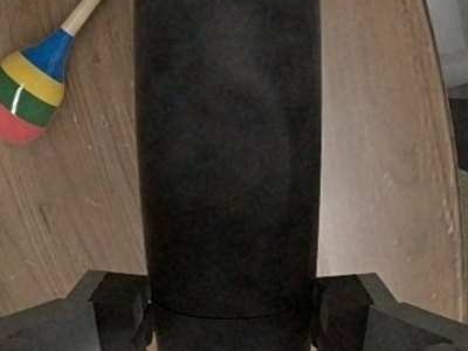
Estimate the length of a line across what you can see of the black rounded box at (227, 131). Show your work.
Actual span ≈ 3.8 cm
Edges: (135, 131), (321, 131)
Span in the image = 321 − 135 = 186 px
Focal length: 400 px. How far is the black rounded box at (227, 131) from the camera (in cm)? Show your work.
Distance from the camera = focal length × actual span ÷ span in the image = 400 × 3.8 ÷ 186 = 8.2 cm
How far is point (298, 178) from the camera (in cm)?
7.7
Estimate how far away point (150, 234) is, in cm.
8.0
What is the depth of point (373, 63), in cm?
28.6
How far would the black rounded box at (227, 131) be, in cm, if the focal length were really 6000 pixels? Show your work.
Distance from the camera = focal length × actual span ÷ span in the image = 6000 × 3.8 ÷ 186 = 122.6 cm
